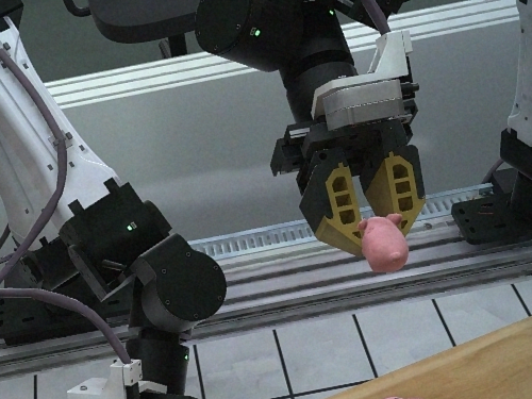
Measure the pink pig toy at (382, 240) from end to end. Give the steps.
Real size ≈ 4.0 cm
Opposite edges: (378, 217), (389, 272)
Apparent size = √((389 − 378)² + (272 − 217)²) = 56 px
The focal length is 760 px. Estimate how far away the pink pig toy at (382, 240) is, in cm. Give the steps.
Distance = focal length × real size ÷ apparent size = 760 × 4.0 ÷ 56 = 54.3 cm
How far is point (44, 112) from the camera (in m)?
0.643
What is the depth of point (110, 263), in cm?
63.8
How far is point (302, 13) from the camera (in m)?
0.581
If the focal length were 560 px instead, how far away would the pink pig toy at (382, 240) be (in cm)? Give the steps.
Distance = focal length × real size ÷ apparent size = 560 × 4.0 ÷ 56 = 40.0 cm
